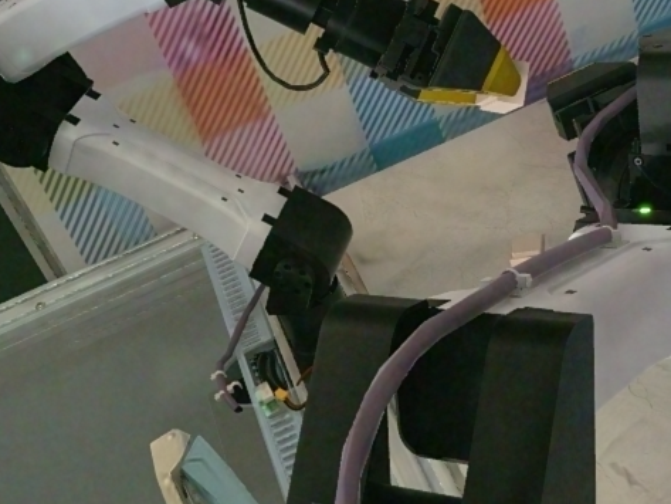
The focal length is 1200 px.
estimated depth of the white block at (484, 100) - 88.3 cm
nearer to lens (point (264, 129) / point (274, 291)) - Point (274, 291)
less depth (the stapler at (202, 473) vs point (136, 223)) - The stapler at (202, 473)
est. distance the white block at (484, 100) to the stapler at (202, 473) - 38.2 cm
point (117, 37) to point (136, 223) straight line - 22.2 cm
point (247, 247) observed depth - 101.7 cm
